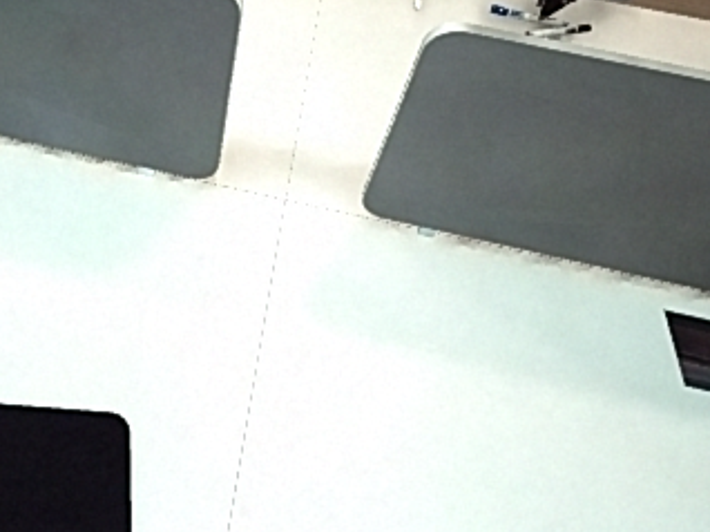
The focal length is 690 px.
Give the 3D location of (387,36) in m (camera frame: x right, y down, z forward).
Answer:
(0.056, -0.418, 1.242)

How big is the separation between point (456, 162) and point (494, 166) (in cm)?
4.4

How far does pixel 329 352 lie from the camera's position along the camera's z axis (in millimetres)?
865

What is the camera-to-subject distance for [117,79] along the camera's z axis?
787mm

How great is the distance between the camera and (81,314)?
800 mm

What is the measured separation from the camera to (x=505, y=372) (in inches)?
36.08

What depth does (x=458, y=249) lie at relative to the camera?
1.005 meters

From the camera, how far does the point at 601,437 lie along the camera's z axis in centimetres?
90.4

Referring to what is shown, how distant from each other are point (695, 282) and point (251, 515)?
0.658 metres

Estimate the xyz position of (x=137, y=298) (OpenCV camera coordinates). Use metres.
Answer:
(-0.269, 0.039, 0.831)

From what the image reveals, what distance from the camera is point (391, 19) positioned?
1.276m

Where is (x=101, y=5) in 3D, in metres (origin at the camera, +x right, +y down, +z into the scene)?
(-0.280, -0.289, 0.699)

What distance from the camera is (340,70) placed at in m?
1.160

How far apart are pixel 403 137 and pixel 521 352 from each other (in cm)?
30.2

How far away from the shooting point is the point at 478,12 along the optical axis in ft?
4.425
